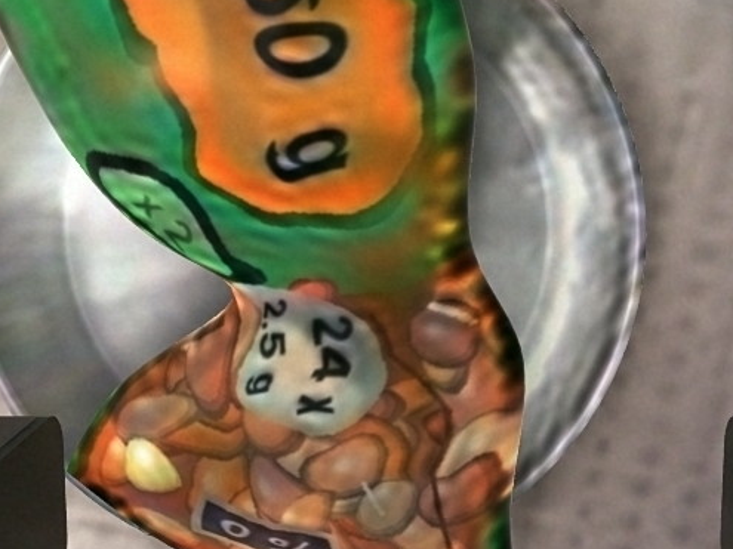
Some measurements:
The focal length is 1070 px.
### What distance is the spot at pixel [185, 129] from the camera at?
Measured from the camera, the spot at pixel [185, 129] is 19 cm away.

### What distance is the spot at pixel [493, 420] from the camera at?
Measured from the camera, the spot at pixel [493, 420] is 21 cm away.

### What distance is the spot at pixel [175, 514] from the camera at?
Measured from the camera, the spot at pixel [175, 514] is 22 cm away.

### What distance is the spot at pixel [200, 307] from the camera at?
Measured from the camera, the spot at pixel [200, 307] is 24 cm away.

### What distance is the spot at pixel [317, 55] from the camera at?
Measured from the camera, the spot at pixel [317, 55] is 18 cm away.

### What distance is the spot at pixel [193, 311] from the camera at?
Measured from the camera, the spot at pixel [193, 311] is 24 cm away.

